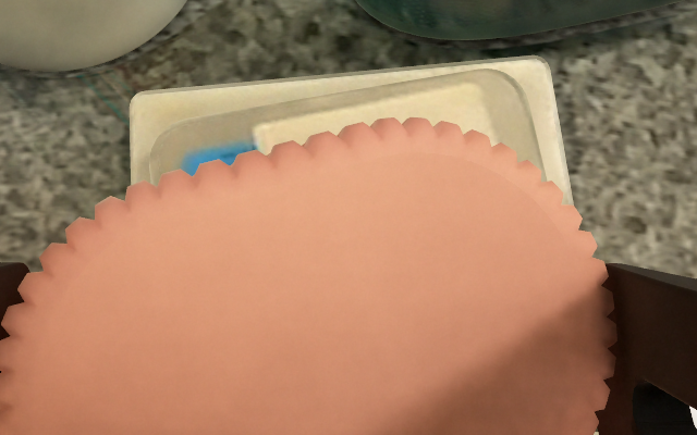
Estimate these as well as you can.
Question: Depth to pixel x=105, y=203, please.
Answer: 7.0 cm

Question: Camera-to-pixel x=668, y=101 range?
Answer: 18.6 cm

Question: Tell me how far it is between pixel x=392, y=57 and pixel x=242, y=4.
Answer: 4.3 cm

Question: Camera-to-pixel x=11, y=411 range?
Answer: 6.2 cm

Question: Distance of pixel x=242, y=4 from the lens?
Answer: 19.4 cm

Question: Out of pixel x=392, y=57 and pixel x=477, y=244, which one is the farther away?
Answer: pixel x=392, y=57

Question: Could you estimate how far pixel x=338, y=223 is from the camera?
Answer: 7.1 cm

